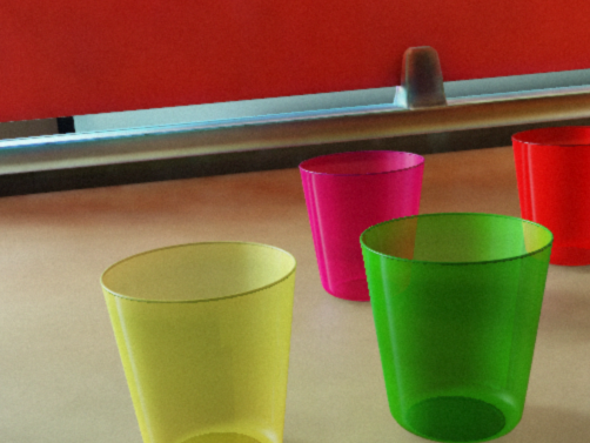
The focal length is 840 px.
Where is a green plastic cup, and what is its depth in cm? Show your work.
Position in the image: (448, 315)
Endpoints: (375, 328), (537, 328)
Apparent span = 537 − 375 = 162 px
True span ≈ 6.4 cm
Distance from the camera = focal length × true span / apparent span = 840 × 6.4 / 162 = 33.2 cm
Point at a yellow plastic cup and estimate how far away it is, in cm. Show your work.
Position in the image: (198, 373)
Endpoints: (122, 364), (288, 364)
Apparent span = 288 − 122 = 166 px
True span ≈ 6.5 cm
Distance from the camera = focal length × true span / apparent span = 840 × 6.5 / 166 = 32.9 cm
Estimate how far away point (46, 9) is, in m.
0.949
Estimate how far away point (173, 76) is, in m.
0.987
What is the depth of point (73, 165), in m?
0.962
